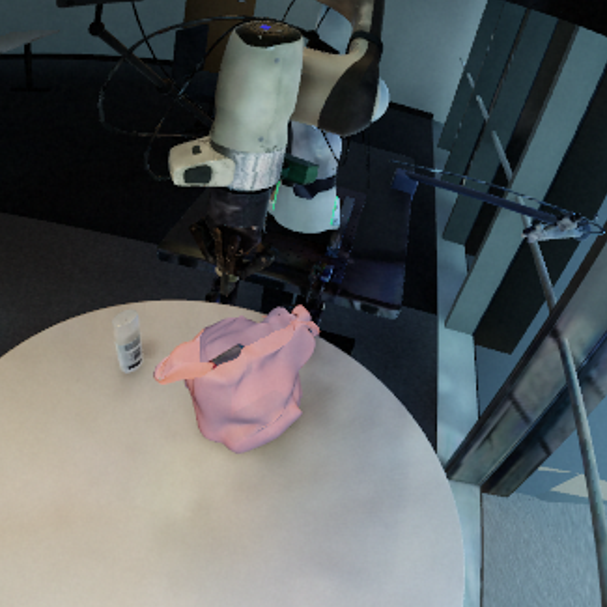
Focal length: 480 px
**Please report the distance between the lens and the pink bag @ x=266, y=387. Answer in inches. Return JSON.**
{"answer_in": 26.4}

**Measured from the camera, is pixel x=424, y=424 farther than pixel x=578, y=408? Return JSON.**
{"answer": true}

**What's the z-distance of pixel x=421, y=518 from the camera, in inches? Return JSON.**
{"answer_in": 26.8}

**What's the depth to pixel x=200, y=176, in inches? Return JSON.**
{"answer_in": 19.8}

**Is pixel x=103, y=522 nearer the camera than pixel x=225, y=471, or is it the reverse? Return JSON.**
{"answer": "pixel x=103, y=522"}

**What depth would a depth sensor at the camera report for pixel x=273, y=460, in inches? Return JSON.**
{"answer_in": 28.5}

